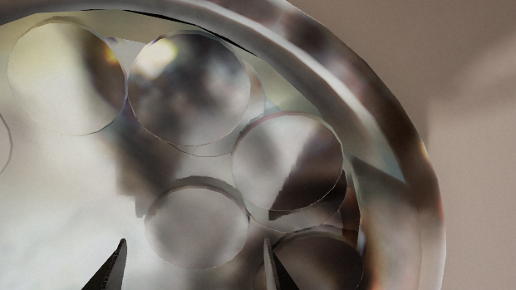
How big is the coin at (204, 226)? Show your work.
Real size ≈ 2.4 cm
Endpoints: (143, 226), (248, 226)
Size in pixels = 248 - 143 = 105 px
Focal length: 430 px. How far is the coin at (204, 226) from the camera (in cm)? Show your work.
Depth = focal length × real size / size in pixels = 430 × 2.4 / 105 = 9.8 cm
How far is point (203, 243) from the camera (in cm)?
10.4
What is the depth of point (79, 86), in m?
0.089
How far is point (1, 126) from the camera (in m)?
0.093
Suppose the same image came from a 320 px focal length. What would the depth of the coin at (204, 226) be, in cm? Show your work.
Depth = focal length × real size / size in pixels = 320 × 2.4 / 105 = 7.3 cm
